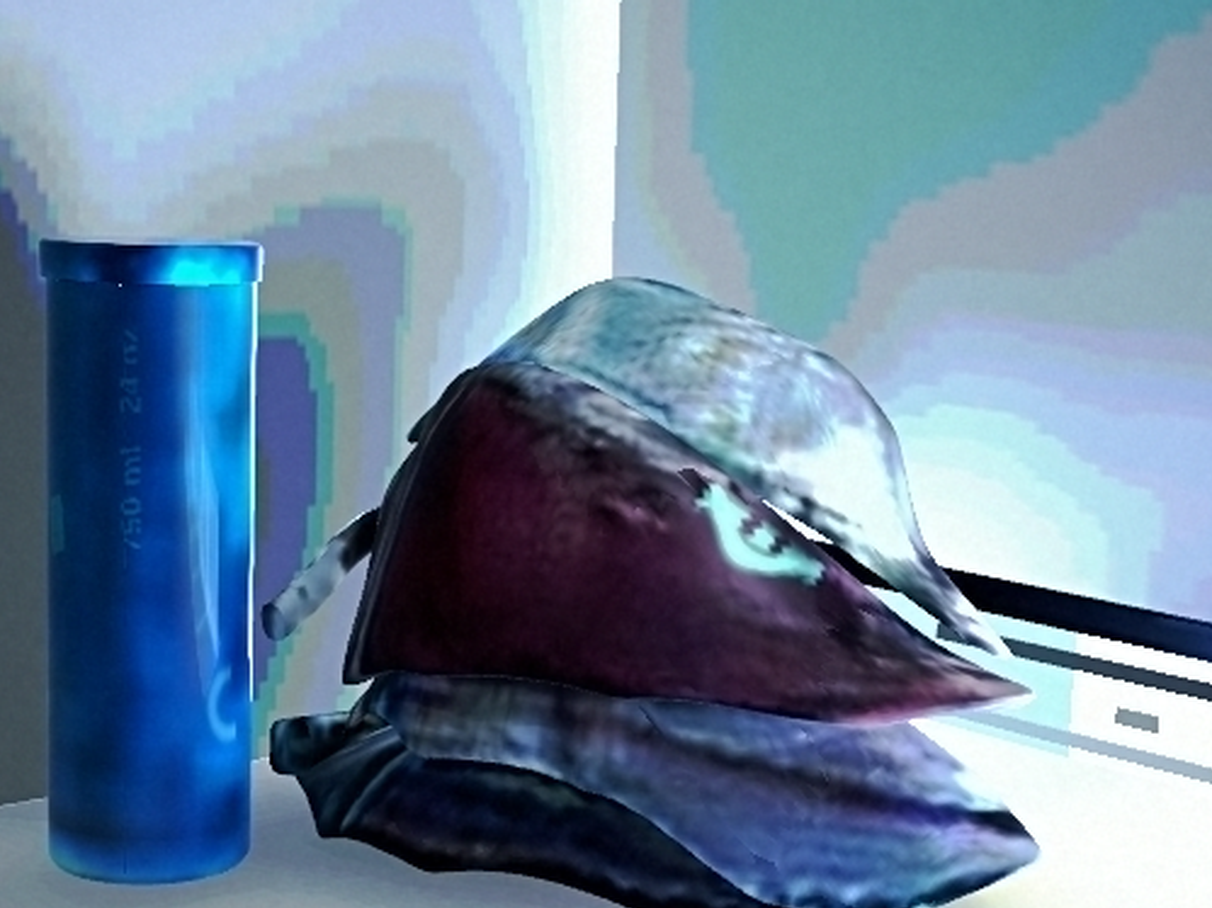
how long is the blue cylindrical container actually, not in the image 22.0 cm.
Depth reading at the blue cylindrical container? 72.7 cm.
Width across the blue cylindrical container, please. 6.9 cm.
Along the viewing direction, how far away is the dark red peaked cap at pixel (491, 535)? 72.2 cm.
